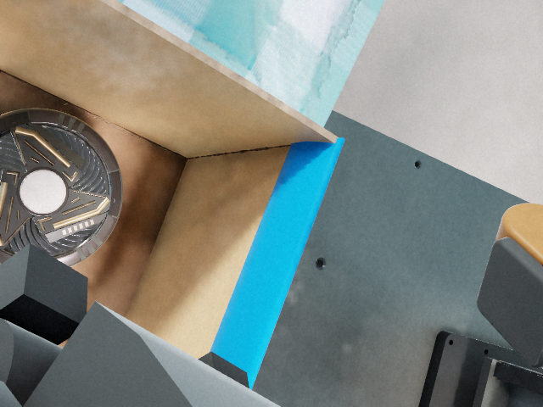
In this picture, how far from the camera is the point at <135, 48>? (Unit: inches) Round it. 7 inches
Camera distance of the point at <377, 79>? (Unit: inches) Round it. 47 inches
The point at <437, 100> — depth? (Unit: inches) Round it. 50 inches
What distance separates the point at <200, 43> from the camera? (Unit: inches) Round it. 11 inches
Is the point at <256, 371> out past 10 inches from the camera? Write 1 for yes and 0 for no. 0
